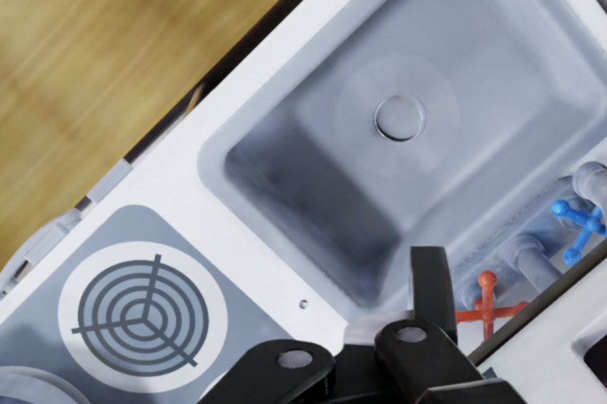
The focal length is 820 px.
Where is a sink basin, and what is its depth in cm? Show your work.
Location: (426, 121)
Edges: (325, 24), (513, 217)
Apparent span = √((513 - 325)² + (217 - 24)²) = 269 px
Real span ≈ 18.6 cm
Distance from the camera = focal length × real span / apparent span = 820 × 18.6 / 269 = 56.7 cm
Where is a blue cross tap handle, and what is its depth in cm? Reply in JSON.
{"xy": [587, 221], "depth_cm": 52.9}
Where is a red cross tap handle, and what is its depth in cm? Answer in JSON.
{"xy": [485, 306], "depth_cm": 54.5}
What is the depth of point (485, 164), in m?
0.633
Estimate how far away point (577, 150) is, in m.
0.572
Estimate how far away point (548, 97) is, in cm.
62.7
